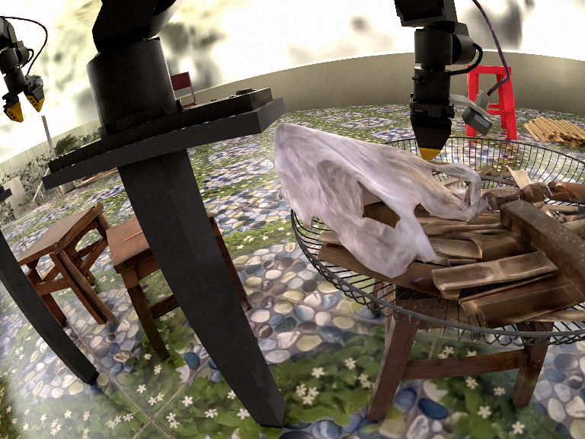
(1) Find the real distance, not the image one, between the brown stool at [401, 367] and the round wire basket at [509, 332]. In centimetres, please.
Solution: ~21.9 centimetres
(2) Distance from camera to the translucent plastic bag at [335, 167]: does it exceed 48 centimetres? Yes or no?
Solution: No
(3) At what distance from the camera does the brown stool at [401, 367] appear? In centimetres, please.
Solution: ~31.8 centimetres
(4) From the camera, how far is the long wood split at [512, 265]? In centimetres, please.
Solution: ~22.1 centimetres
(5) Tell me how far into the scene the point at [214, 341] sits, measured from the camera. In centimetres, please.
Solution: ~28.0 centimetres
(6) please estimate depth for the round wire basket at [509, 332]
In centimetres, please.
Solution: ~13.4 centimetres
